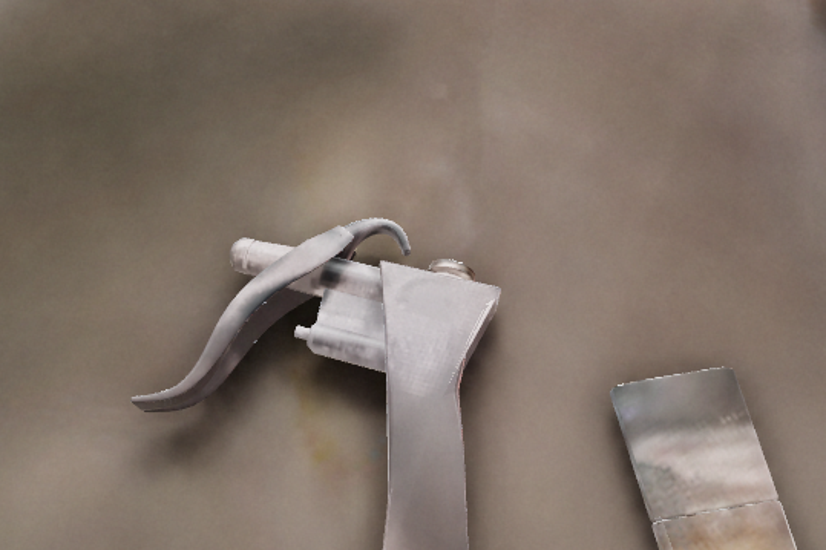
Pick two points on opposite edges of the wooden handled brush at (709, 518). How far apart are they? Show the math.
Physical size ≈ 3.7 cm
Endpoints: (655, 536), (778, 496)
Size in pixels = √((778 - 655)² + (536 - 496)²) = 129 px
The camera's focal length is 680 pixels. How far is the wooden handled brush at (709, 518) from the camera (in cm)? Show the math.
Depth = focal length · physical size / size in pixels = 680 · 3.7 / 129 = 19.5 cm
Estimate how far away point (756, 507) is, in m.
0.186
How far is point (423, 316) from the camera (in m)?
0.206
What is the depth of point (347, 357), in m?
0.207
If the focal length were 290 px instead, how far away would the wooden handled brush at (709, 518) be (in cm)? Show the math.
Depth = focal length · physical size / size in pixels = 290 · 3.7 / 129 = 8.3 cm
